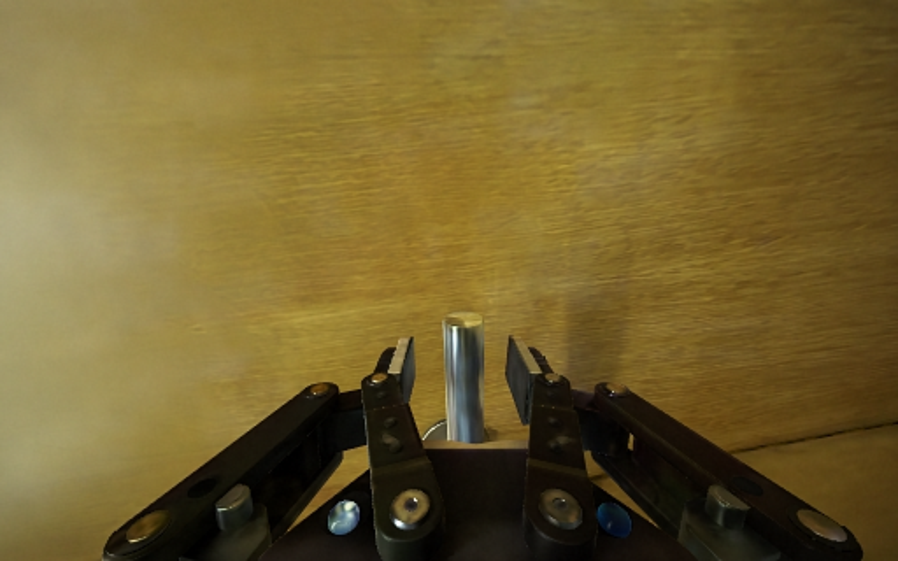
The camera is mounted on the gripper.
> How far the fingers are from the spot at pixel (821, 211), in centimetres? Reply in plain English.
Estimated at 24.9 centimeters.
> Q: how far are the fingertips from the spot at pixel (99, 30), in centimetres? Reply in plain English.
Something like 21.1 centimeters.
> I need the approach-axis distance from the fingertips to the spot at pixel (255, 309). Use centimetres. Reply in plain English.
That'd be 2.5 centimeters.
> what's the side-to-side gap from the fingers to the spot at pixel (255, 309)
Use centimetres. Reply in plain English.
11.3 centimeters left, approximately.
> How much should the hand move up or down, in its own frame, to line up with the spot at pixel (255, 309), in centimetres? Reply in plain English.
A correction of 1.5 centimeters up.
